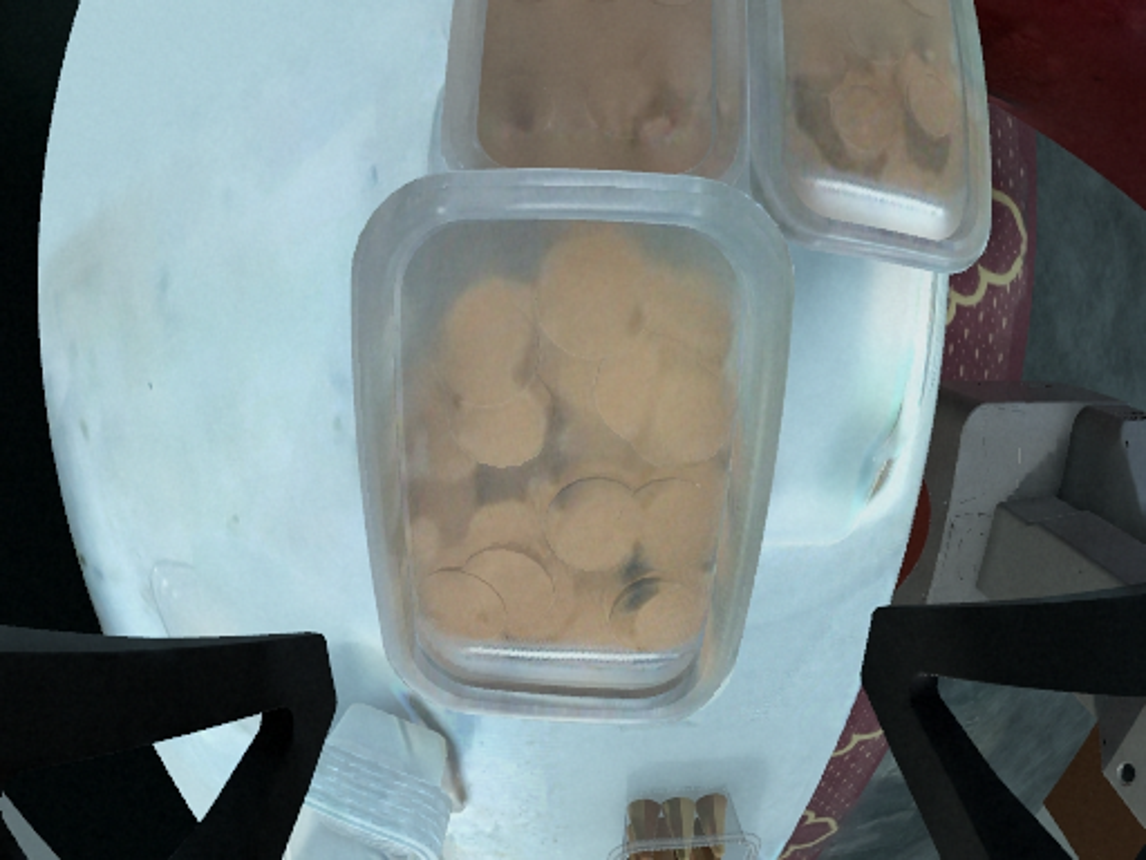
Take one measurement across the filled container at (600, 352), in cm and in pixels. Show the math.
Actual size ~ 7.7 cm
Opposite edges: (356, 446), (778, 446)
Size in the image = 778 - 356 = 422 px
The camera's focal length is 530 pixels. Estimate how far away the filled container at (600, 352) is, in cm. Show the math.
Distance from the camera = focal length * actual size / size in the image = 530 * 7.7 / 422 = 9.7 cm
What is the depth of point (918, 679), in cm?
6.1
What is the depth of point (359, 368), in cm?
9.2
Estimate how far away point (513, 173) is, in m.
0.08
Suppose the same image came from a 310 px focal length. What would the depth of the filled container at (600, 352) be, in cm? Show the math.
Distance from the camera = focal length * actual size / size in the image = 310 * 7.7 / 422 = 5.7 cm
